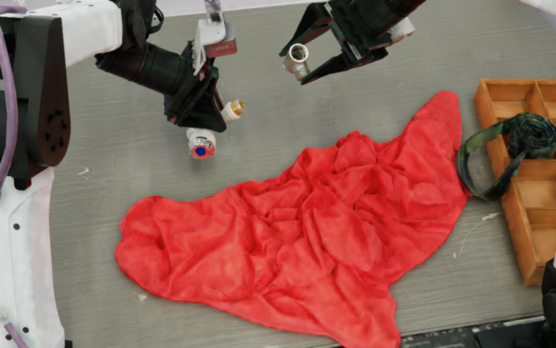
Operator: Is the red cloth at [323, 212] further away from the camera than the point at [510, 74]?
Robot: nope
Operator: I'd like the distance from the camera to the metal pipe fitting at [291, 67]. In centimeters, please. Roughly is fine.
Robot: 80 centimetres
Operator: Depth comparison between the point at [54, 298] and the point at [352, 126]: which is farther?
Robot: the point at [352, 126]
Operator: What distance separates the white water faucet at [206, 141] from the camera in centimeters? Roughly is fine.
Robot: 86 centimetres
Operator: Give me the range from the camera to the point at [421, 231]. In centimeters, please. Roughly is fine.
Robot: 86 centimetres
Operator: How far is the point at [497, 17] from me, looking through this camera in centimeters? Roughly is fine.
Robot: 118 centimetres
